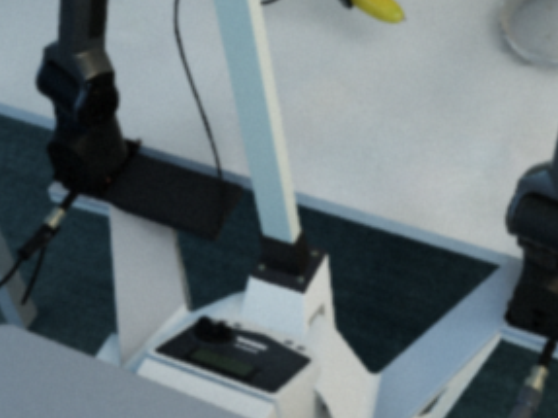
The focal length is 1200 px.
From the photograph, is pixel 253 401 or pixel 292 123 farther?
pixel 292 123

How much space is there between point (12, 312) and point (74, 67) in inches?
38.91

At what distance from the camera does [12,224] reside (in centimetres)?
249.1

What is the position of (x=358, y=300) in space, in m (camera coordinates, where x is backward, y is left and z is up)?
(-2.271, -0.150, -0.172)

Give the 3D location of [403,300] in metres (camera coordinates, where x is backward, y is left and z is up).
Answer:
(-2.259, -0.233, -0.171)

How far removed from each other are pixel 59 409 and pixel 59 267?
1.17 meters

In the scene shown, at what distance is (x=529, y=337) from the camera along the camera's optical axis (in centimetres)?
129.3

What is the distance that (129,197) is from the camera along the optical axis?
4.884ft

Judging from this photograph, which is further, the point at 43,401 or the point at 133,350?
the point at 133,350

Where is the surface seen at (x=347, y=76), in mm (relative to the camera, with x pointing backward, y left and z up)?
(-1586, -90, 175)

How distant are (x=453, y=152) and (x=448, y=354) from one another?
0.28 metres

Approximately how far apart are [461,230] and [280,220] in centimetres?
22.8

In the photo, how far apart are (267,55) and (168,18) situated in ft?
1.94

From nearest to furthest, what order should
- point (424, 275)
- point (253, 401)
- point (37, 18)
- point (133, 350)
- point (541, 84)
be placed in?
point (253, 401) < point (133, 350) < point (541, 84) < point (37, 18) < point (424, 275)

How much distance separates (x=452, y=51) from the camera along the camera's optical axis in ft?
5.23

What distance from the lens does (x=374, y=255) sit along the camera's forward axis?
7.657ft

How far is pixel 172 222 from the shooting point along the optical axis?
146.0 centimetres

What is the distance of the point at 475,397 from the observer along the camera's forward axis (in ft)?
6.93

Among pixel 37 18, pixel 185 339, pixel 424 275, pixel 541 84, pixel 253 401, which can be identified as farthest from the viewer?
pixel 424 275

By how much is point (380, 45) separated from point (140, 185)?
38.3 cm

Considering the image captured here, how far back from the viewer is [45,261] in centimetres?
241.7

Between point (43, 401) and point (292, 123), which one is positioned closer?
point (43, 401)

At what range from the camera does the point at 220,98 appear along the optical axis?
158.7 centimetres
